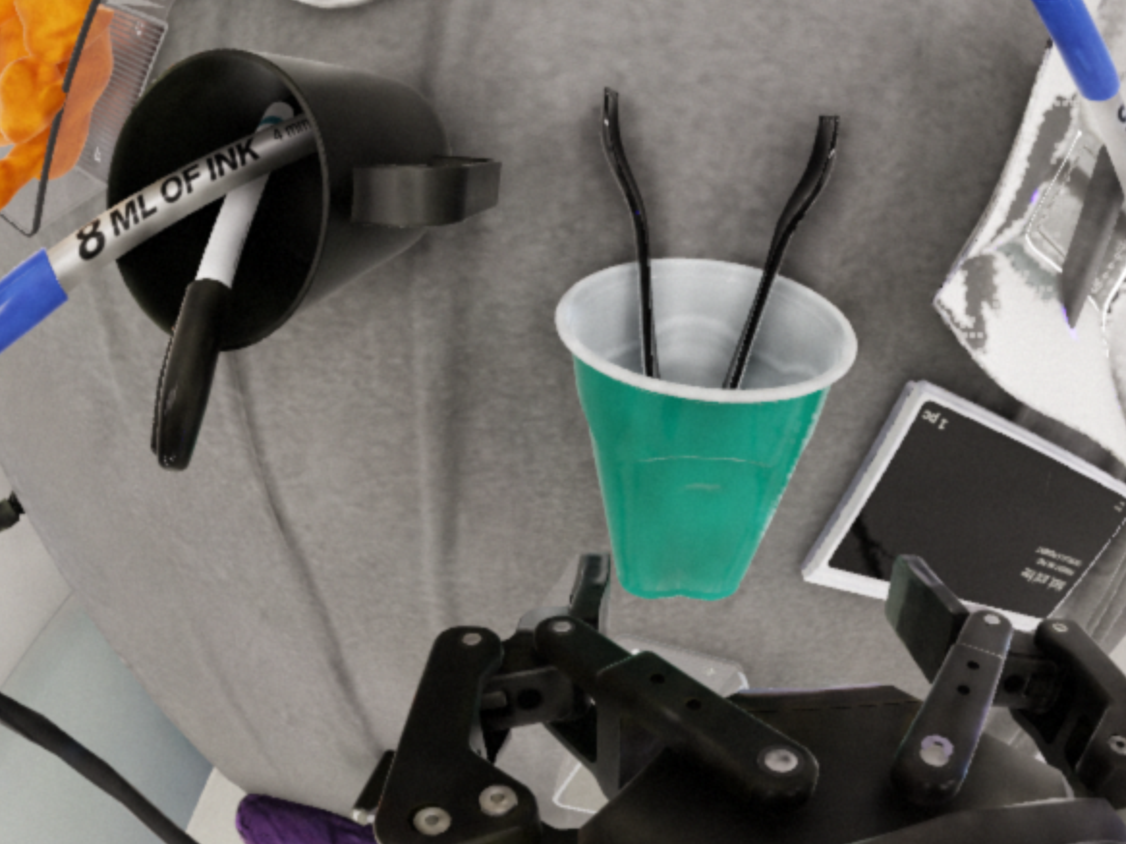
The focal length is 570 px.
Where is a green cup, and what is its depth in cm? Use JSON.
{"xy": [696, 474], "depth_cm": 17.4}
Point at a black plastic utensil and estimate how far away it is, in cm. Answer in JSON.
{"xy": [816, 168], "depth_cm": 18.0}
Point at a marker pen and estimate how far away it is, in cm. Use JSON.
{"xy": [182, 190], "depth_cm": 10.6}
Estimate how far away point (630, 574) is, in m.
0.229
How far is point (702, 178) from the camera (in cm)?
19.4
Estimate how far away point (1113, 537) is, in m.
0.280
